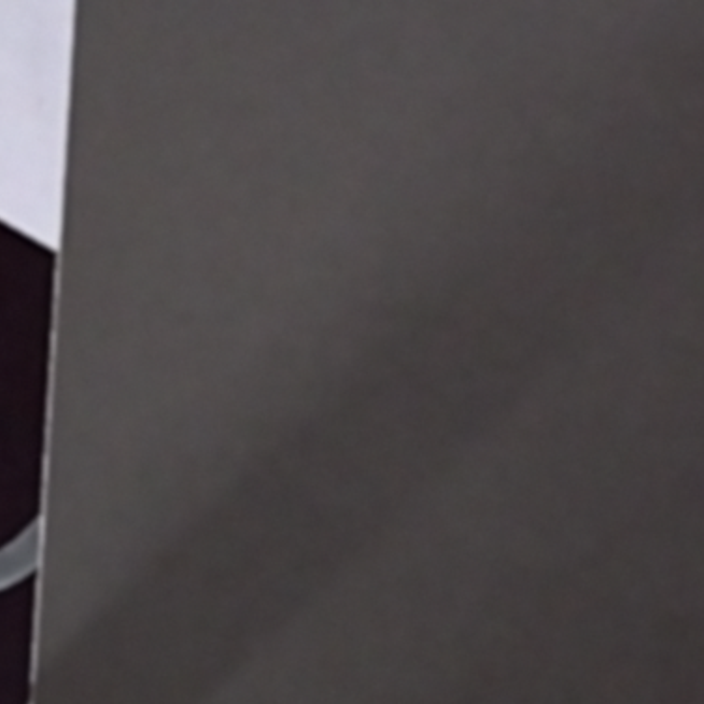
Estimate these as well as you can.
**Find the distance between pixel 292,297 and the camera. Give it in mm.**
Roughly 90 millimetres from the viewpoint.

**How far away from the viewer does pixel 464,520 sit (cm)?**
Looks like 8.1 centimetres.

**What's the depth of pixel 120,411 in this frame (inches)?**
Estimated at 3.5 inches.

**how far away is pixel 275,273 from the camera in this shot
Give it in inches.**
That's 3.6 inches.

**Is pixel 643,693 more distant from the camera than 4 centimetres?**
Yes

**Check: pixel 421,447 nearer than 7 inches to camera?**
Yes

